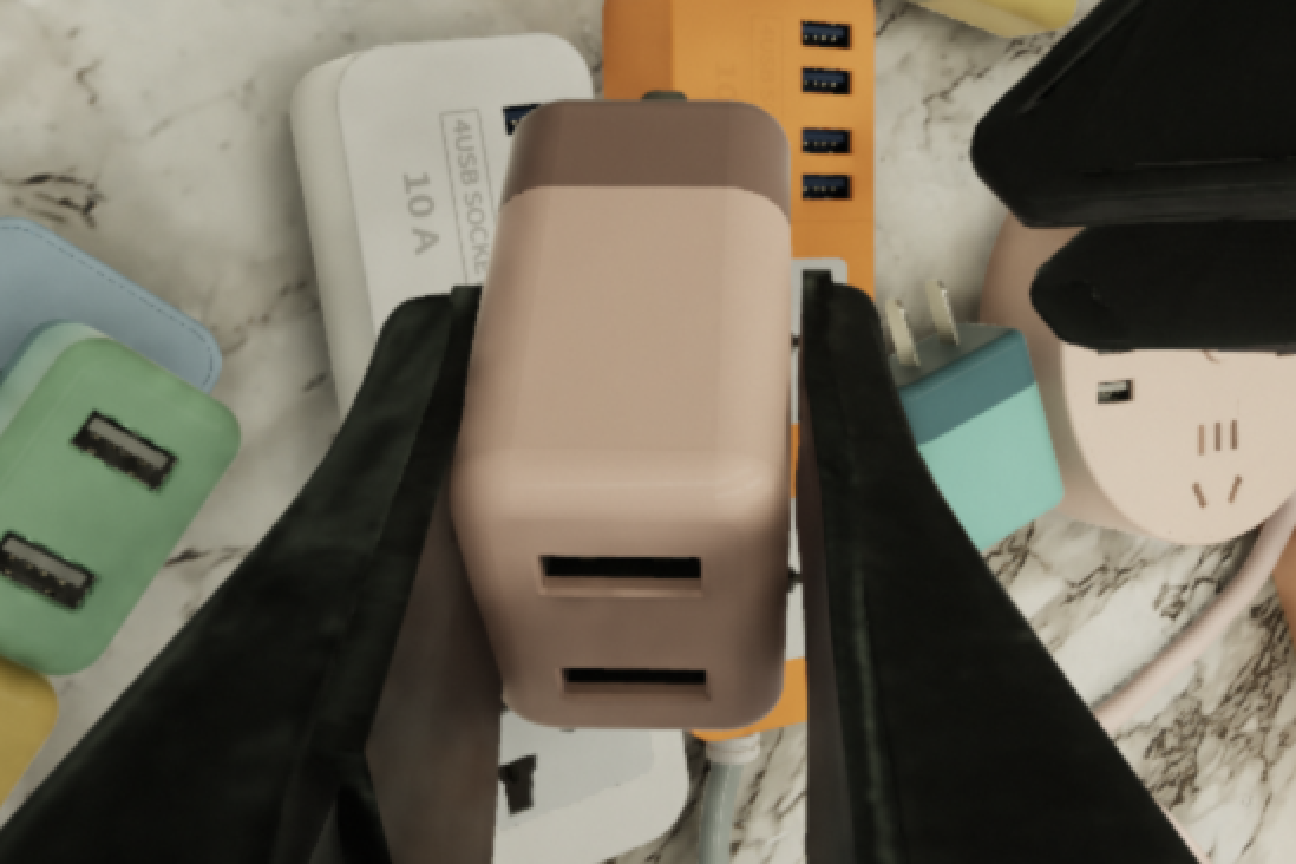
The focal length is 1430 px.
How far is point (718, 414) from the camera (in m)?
0.109
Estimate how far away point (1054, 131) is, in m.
0.162
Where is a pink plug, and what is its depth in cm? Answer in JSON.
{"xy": [617, 265], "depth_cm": 11.9}
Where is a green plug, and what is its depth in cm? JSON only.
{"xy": [88, 449], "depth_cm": 18.9}
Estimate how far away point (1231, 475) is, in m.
0.371
